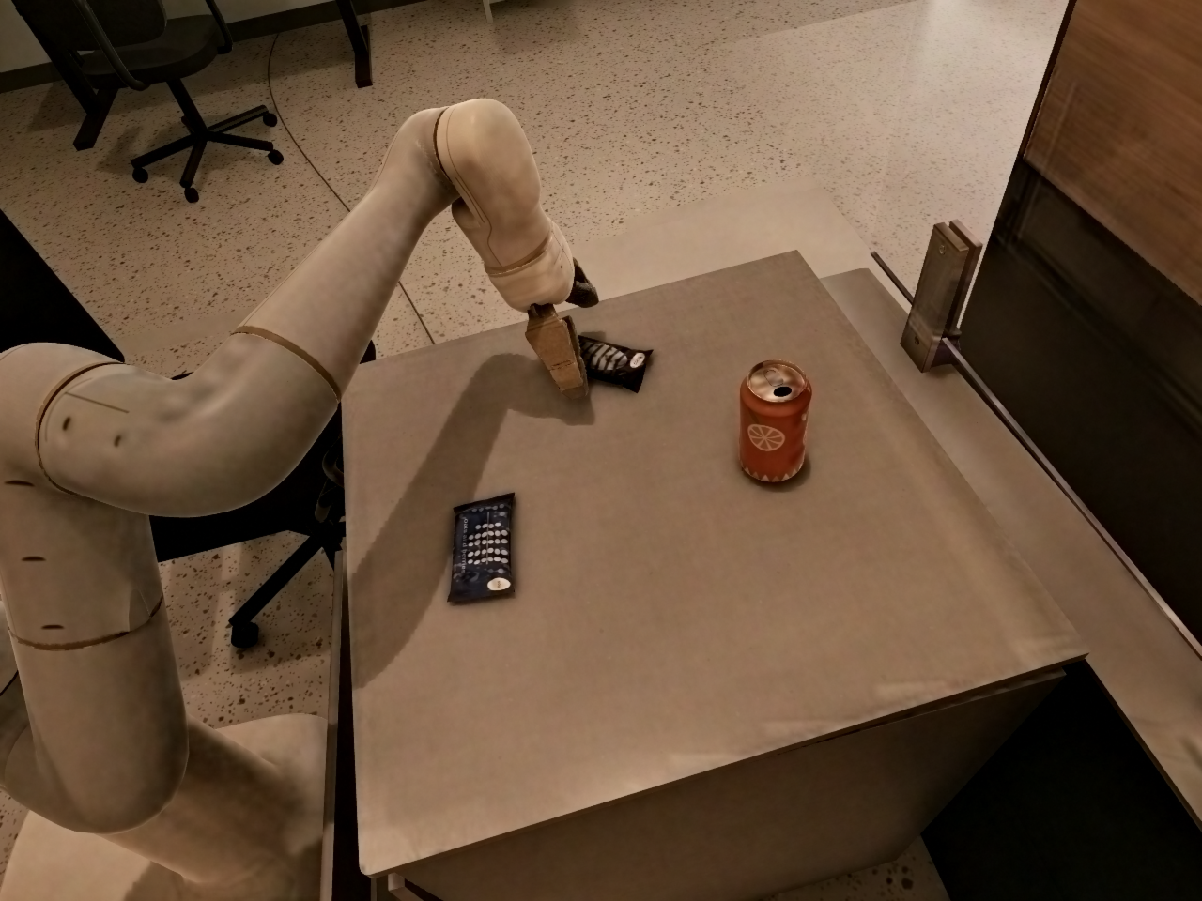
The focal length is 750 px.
Tell me the distance between the orange red soda can at (786,393) and the snack bar at (474,576). 34.8 centimeters.
How much is the width of the snack bar at (474,576)? 6.0 centimeters.
Any idea how wide the orange red soda can at (786,393) is? 6.4 centimeters.
What is the real-world size of the orange red soda can at (786,393) at its longest? 12.8 centimeters.
